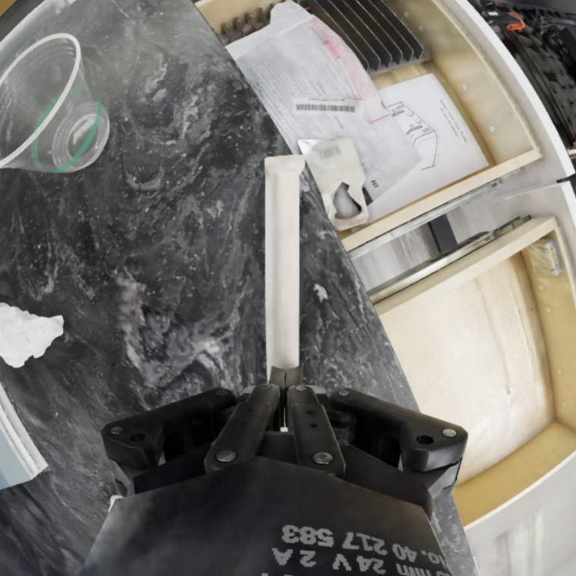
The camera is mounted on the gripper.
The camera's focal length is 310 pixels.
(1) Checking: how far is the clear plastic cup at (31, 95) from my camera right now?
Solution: It's roughly 14.9 centimeters from the lens.
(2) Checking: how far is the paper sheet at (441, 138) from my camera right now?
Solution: It's roughly 32.5 centimeters from the lens.
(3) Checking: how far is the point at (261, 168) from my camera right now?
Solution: It's roughly 19.4 centimeters from the lens.
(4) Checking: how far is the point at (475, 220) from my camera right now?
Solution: It's roughly 100.9 centimeters from the lens.
